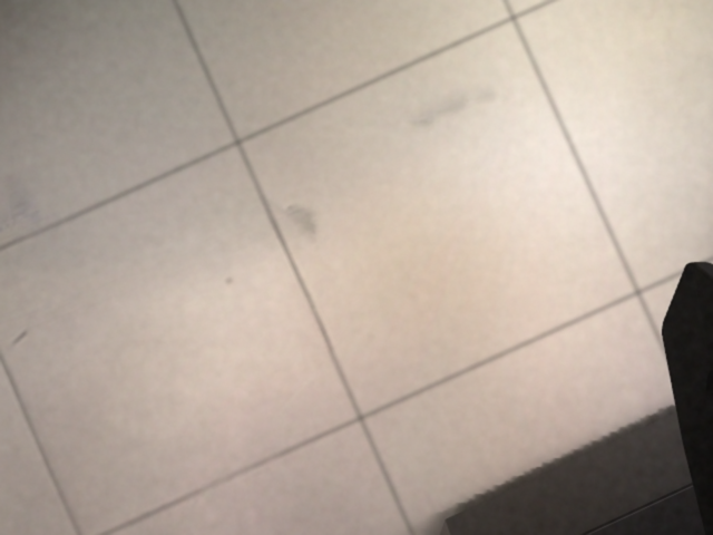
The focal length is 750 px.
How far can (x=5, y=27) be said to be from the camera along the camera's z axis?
1007mm

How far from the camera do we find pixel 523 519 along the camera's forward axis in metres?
0.832

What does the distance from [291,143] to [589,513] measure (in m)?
0.578

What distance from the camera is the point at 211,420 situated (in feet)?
3.267

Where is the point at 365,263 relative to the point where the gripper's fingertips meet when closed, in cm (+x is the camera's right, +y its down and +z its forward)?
(1.7, -0.9, 89.0)

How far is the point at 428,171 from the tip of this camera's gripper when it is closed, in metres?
0.907

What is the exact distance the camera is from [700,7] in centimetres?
100.2

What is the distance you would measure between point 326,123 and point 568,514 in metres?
0.564

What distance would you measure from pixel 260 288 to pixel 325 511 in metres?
0.307

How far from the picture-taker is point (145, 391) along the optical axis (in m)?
0.997

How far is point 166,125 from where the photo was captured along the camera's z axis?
100.3 cm

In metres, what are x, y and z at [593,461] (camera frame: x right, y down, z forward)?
(0.285, 0.234, 0.906)

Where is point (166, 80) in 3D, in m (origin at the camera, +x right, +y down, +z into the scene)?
(-0.254, -0.249, 1.005)

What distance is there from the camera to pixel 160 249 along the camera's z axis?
1.000 metres

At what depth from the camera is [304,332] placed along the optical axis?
0.997 m

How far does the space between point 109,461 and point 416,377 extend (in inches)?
16.57

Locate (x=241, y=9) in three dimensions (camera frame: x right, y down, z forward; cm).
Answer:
(-15.4, -34.5, 100.6)

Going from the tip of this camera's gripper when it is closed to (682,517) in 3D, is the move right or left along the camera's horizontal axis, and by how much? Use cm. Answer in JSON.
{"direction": "right", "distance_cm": 32.2}

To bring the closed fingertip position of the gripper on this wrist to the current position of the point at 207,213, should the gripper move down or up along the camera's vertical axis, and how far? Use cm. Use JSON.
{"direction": "up", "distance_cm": 7.6}

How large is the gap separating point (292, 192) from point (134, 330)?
0.279 meters

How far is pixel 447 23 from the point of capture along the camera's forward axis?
1.004 metres

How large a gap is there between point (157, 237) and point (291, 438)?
1.050ft
